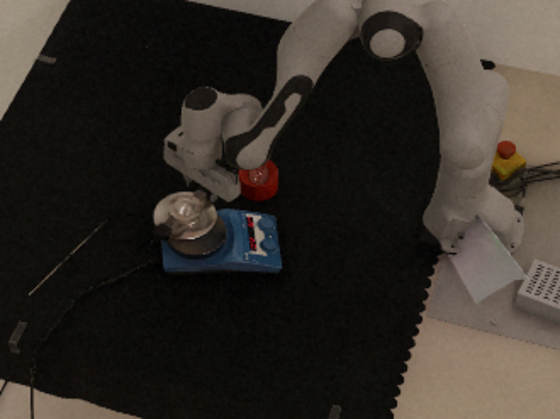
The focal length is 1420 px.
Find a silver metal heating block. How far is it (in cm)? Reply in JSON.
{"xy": [196, 209], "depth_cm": 322.4}
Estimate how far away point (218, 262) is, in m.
3.205
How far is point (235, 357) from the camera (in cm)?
310.4
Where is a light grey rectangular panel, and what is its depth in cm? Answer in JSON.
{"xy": [479, 262], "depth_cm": 315.5}
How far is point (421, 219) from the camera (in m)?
3.325
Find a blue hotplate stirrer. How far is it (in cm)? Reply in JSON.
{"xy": [252, 241], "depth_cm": 324.5}
